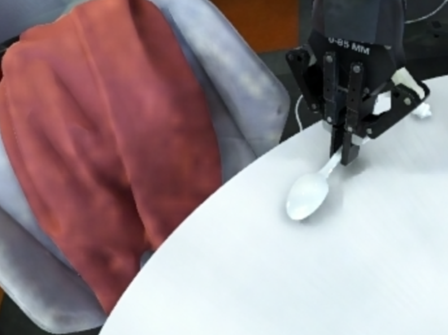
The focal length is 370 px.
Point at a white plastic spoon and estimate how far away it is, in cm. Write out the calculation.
Location: (304, 194)
Edge pixels: (287, 214), (336, 164)
Span in pixels = sqrt((336 - 287)**2 + (214 - 164)**2) = 70 px
True span ~ 6.3 cm
Depth = focal length * true span / span in pixels = 370 * 6.3 / 70 = 33.3 cm
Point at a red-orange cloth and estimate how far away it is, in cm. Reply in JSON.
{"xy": [101, 156], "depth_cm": 46.3}
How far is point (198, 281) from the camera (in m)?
0.300
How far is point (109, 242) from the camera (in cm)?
47.2
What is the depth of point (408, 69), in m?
1.489
